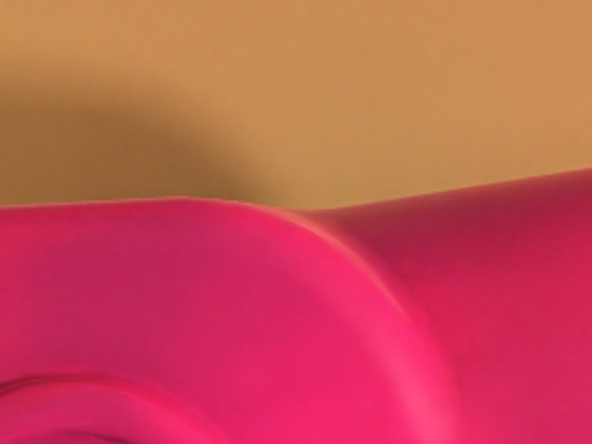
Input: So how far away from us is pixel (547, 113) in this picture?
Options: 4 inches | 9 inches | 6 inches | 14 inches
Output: 6 inches
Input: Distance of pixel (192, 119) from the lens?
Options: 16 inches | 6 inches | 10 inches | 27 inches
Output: 6 inches
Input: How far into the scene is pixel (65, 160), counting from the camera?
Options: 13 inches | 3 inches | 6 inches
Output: 6 inches
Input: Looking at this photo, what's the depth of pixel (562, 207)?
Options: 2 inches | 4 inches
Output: 4 inches
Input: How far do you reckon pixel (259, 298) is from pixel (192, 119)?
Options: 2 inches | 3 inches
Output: 3 inches
